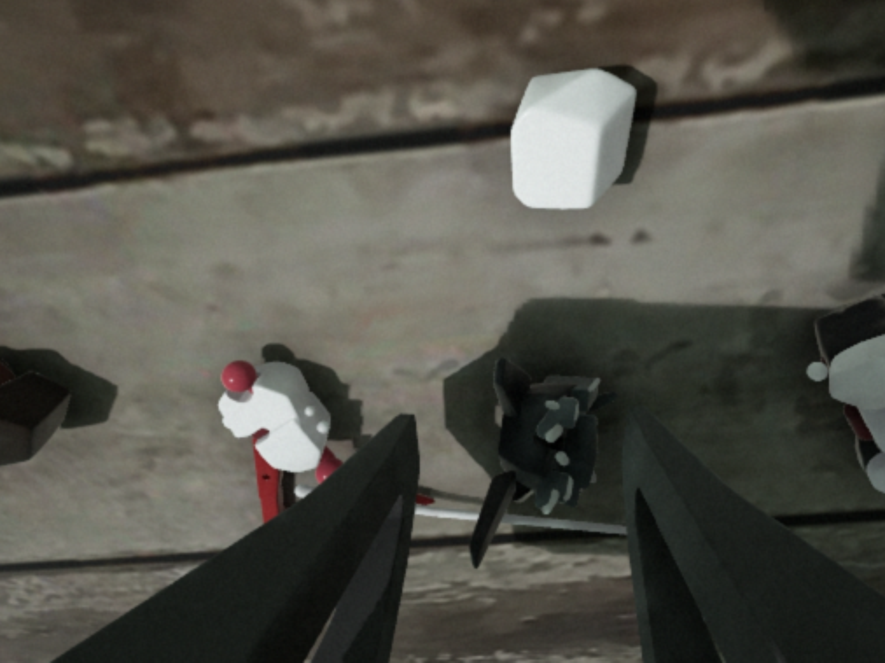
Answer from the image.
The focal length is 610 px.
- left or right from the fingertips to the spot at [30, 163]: Left.
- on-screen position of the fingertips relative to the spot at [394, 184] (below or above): Below.
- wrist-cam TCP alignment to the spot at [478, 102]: 0.6cm left, then 5.8cm up.
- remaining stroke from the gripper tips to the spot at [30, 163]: 1.3cm.
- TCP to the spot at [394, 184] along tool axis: 1.2cm.
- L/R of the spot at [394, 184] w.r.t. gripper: Left.
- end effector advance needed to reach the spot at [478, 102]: 1.2cm.
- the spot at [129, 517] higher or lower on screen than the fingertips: Lower.
